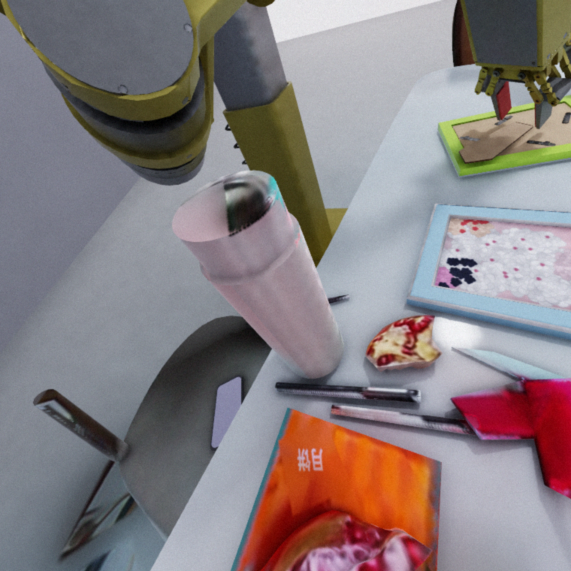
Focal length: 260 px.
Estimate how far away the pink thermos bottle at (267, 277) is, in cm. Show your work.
Actual size ~ 6.1 cm
Edge pixels: (230, 304), (308, 249)
Size in pixels = sqrt((308 - 230)**2 + (304 - 249)**2) = 95 px
Depth = focal length * actual size / size in pixels = 260 * 6.1 / 95 = 16.7 cm
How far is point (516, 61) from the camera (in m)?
0.317
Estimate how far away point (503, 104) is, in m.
0.415
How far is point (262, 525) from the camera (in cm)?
18.4
